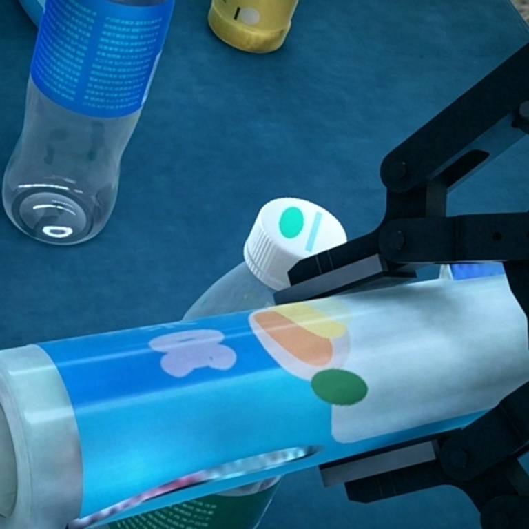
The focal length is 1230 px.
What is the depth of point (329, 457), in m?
0.328
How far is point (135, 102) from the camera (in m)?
0.648
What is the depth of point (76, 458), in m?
0.281
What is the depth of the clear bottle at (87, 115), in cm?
65.4
